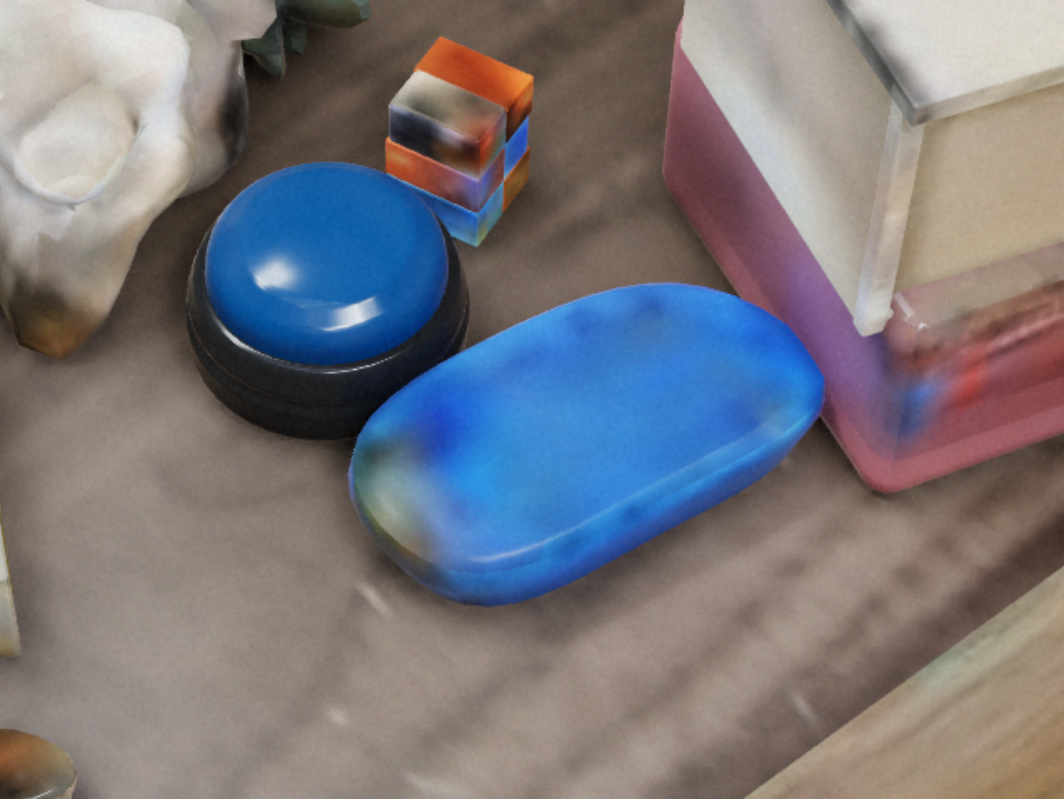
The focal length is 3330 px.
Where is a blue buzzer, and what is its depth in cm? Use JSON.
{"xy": [306, 256], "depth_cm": 101.7}
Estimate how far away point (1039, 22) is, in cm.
89.2
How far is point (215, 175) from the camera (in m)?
1.095
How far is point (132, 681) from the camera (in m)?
0.988
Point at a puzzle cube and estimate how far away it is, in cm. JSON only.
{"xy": [459, 147], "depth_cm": 105.3}
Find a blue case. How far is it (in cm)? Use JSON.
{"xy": [496, 437], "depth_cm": 100.3}
